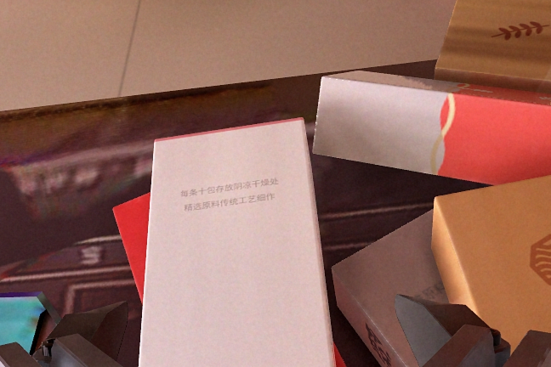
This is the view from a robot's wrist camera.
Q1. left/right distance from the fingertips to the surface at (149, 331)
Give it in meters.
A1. 0.050 metres to the left.

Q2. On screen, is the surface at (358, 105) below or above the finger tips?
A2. Above.

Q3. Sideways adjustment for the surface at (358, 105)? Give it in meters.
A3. 0.063 metres to the right.

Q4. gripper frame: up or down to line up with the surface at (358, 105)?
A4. Up.

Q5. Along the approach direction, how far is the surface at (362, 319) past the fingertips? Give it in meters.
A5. 0.131 metres.

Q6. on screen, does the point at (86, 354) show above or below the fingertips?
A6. Below.

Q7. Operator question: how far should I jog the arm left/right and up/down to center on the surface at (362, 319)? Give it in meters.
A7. 0.061 metres to the right; 0.052 metres down.

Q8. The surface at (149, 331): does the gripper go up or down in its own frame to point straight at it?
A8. Down.

